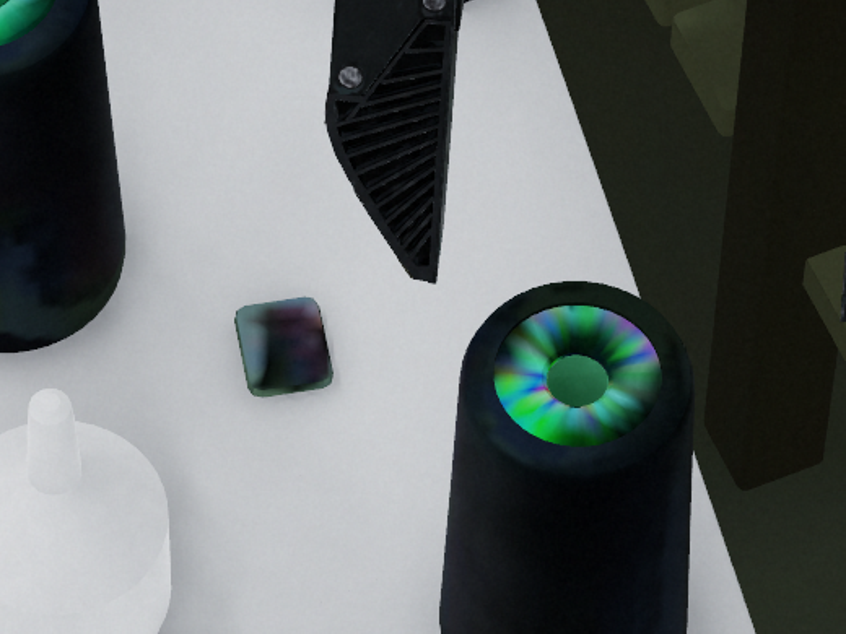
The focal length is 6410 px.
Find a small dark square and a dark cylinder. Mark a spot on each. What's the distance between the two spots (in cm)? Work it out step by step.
Small dark square: pixel (283, 363), depth ≈ 147.9 cm
Dark cylinder: pixel (532, 485), depth ≈ 134.1 cm
Offset across the image ≈ 5.1 cm
Depth offset = 147.9 - 134.1 = 13.8 cm
Straight-line distance = √(offset across the image² + depth offset²) = √(5.1² + 13.8²) = 14.7 cm
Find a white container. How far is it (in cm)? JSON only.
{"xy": [54, 534], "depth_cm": 140.7}
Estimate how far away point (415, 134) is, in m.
1.288
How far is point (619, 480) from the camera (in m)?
1.338
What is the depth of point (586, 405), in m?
1.346
